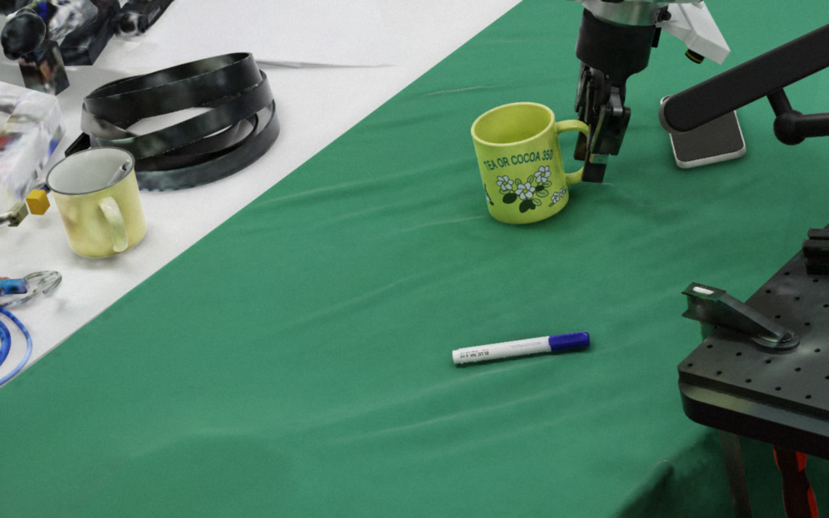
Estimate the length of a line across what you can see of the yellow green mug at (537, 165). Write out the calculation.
Actual span ≈ 12.1 cm
Edge pixels: (523, 102), (549, 216)
Span in pixels = √((549 − 523)² + (216 − 102)²) = 117 px
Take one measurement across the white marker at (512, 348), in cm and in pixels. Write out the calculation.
Actual span ≈ 9.3 cm
Edge pixels: (452, 357), (549, 343)
Span in pixels = √((549 − 452)² + (357 − 343)²) = 98 px
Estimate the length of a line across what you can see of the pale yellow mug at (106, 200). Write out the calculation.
Actual span ≈ 8.7 cm
Edge pixels: (58, 210), (139, 194)
Span in pixels = √((139 − 58)² + (210 − 194)²) = 83 px
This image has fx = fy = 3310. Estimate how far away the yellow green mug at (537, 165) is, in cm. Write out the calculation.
Depth = focal length × actual span ÷ span in pixels = 3310 × 12.1 ÷ 117 = 342.3 cm
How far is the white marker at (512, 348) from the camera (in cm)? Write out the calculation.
Depth = focal length × actual span ÷ span in pixels = 3310 × 9.3 ÷ 98 = 314.1 cm
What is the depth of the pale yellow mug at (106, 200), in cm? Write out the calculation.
Depth = focal length × actual span ÷ span in pixels = 3310 × 8.7 ÷ 83 = 347.0 cm
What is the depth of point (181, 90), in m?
3.58
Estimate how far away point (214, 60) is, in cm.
375.3
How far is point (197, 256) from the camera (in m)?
3.42
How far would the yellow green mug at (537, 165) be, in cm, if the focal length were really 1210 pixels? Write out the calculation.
Depth = focal length × actual span ÷ span in pixels = 1210 × 12.1 ÷ 117 = 125.1 cm
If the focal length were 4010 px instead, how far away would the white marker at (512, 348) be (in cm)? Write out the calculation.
Depth = focal length × actual span ÷ span in pixels = 4010 × 9.3 ÷ 98 = 380.5 cm
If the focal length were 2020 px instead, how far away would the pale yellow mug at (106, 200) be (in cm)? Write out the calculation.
Depth = focal length × actual span ÷ span in pixels = 2020 × 8.7 ÷ 83 = 211.7 cm
